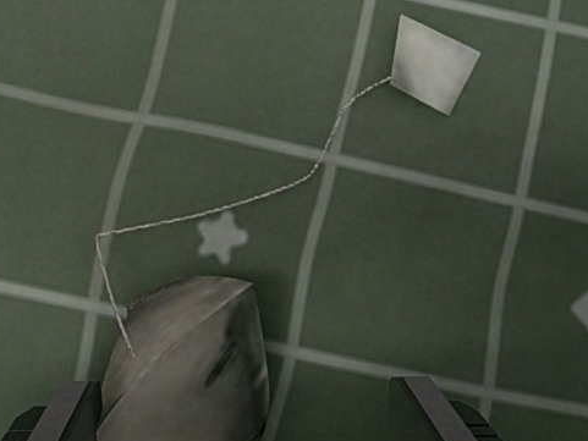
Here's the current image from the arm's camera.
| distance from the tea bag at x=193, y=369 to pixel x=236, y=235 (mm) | 43 |
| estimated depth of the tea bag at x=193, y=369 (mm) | 151 |
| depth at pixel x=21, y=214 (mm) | 178 |
